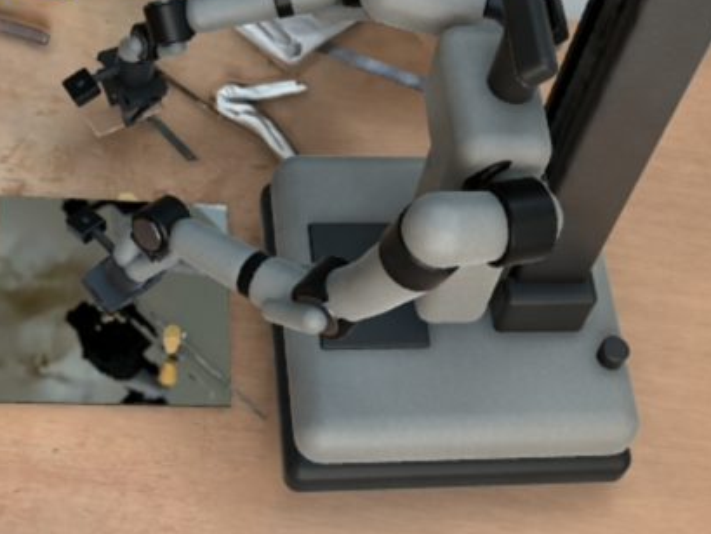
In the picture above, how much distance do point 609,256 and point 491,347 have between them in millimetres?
436

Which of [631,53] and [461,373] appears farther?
[461,373]

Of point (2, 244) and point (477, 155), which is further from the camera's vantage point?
point (2, 244)

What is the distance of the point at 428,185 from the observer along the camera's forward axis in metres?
2.06

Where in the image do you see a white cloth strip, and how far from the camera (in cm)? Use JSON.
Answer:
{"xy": [258, 119], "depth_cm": 253.3}

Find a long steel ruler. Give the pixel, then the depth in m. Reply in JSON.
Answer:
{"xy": [405, 77], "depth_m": 2.654}

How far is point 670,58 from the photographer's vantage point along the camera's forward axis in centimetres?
174.8

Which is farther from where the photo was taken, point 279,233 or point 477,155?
point 279,233

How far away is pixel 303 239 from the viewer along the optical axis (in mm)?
2217

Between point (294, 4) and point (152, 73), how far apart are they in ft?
0.91

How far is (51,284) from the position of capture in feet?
7.66

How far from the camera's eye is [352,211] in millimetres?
2253

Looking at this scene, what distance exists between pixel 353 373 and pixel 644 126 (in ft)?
1.72

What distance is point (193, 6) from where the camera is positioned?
2.22 meters

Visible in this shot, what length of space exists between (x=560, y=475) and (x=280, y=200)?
21.57 inches

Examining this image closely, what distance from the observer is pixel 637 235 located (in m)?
2.56

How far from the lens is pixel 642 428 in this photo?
2.37 metres

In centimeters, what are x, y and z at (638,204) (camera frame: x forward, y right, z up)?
(259.2, 45.9, 10.1)

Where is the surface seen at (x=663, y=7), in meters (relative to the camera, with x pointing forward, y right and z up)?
(1.674, 0.321, 0.271)
